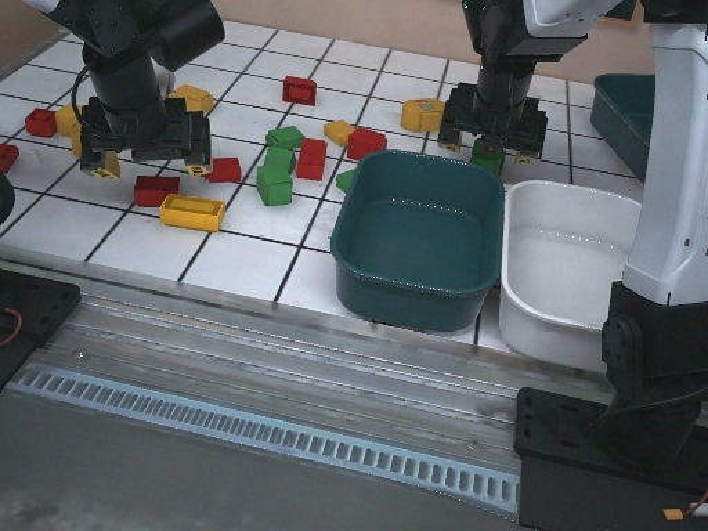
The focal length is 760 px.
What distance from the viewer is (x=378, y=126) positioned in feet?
3.505

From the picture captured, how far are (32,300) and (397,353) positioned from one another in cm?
34.2

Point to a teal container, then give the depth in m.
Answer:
(410,210), 0.896 m

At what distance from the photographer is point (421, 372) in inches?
27.30

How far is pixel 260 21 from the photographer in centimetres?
132.1

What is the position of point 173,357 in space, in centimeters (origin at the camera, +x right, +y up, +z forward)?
(-16.1, -8.2, 67.8)

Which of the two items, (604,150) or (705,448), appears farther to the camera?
(604,150)

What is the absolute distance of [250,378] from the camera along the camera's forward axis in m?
0.667

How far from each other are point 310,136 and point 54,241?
376 millimetres

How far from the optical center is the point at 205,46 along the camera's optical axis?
70.8 centimetres

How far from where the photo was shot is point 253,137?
1008 mm

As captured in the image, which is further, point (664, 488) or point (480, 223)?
point (480, 223)

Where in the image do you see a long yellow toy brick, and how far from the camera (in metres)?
(187,208), 0.823 metres

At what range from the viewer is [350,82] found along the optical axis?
1176mm

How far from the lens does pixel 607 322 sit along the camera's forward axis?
22.84 inches

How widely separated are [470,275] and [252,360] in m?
0.260

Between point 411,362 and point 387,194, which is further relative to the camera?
point 387,194

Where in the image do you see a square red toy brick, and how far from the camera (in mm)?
[43,122], 939 mm

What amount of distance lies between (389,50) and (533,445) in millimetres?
851

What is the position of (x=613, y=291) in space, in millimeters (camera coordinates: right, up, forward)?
(203, -20, 596)

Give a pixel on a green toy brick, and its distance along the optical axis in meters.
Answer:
(268, 180), 0.868 meters

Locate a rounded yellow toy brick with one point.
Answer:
[433, 109]
